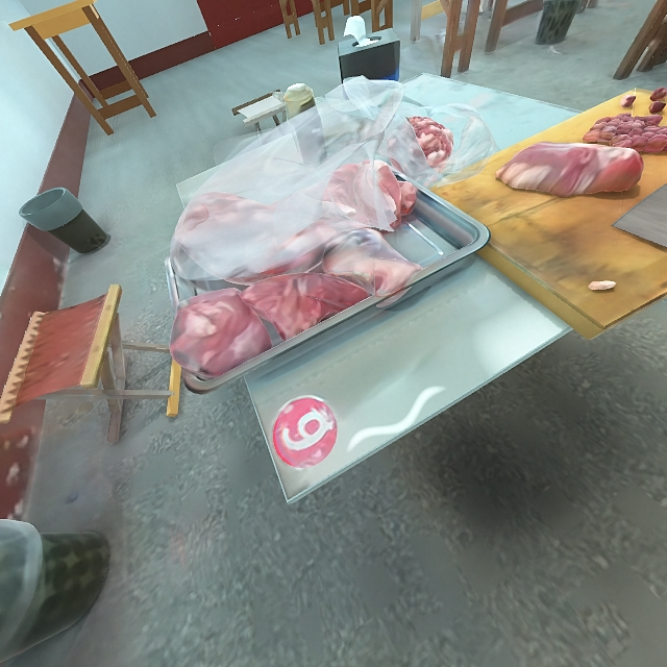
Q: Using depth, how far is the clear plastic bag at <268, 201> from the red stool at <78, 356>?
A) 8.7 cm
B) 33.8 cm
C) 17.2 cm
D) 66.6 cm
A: D)
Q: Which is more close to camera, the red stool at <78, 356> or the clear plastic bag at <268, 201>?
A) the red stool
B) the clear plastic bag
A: B)
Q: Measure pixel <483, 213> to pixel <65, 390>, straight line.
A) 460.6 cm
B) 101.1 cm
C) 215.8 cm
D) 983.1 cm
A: B)
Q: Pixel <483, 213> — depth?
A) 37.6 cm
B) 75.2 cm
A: A)
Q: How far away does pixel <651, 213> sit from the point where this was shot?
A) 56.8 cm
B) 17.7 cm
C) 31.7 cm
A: C)
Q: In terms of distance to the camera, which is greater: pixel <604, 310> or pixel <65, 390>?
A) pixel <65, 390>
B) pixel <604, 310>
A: A)
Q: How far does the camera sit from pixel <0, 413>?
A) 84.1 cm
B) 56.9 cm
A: B)
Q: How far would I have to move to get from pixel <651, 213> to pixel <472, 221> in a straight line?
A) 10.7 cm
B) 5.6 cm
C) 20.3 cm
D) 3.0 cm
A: C)
